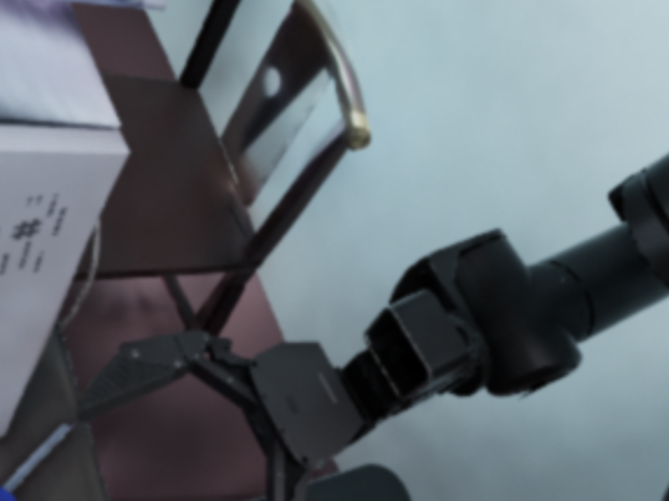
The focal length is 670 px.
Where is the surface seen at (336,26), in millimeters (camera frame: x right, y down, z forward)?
(-5, -330, 1072)

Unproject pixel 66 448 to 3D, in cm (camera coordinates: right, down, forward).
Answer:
(-22.3, 16.4, 51.5)

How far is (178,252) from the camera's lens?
1.111 metres

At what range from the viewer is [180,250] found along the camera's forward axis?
3.662ft

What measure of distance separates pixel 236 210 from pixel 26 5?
95.2 cm

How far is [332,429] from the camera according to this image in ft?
1.349

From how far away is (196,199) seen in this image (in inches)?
47.33

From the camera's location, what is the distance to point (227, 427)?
4.686 feet

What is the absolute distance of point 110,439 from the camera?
1.273 metres

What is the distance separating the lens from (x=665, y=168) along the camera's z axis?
13.46 inches

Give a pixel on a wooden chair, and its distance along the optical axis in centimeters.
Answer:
(150, 199), 114.4 centimeters

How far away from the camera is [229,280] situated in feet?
4.078
